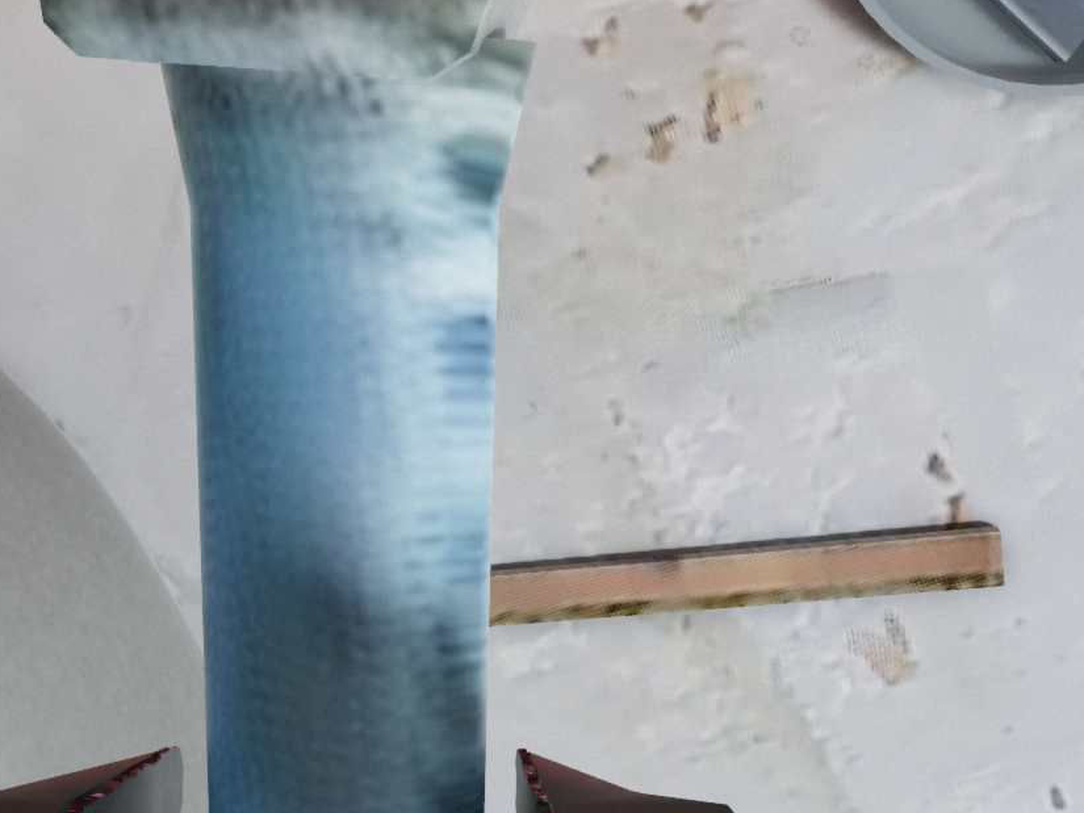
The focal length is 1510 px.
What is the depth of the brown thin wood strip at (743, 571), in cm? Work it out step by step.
Actual size ≈ 2.4 cm
Edges: (742, 549), (747, 606)
Size in the image = sqrt((747 - 742)^2 + (606 - 549)^2) = 57 px
Depth = focal length * actual size / size in the image = 1510 * 2.4 / 57 = 63.6 cm
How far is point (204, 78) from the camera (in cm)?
9.6
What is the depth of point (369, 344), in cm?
9.8
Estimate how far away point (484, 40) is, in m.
0.095
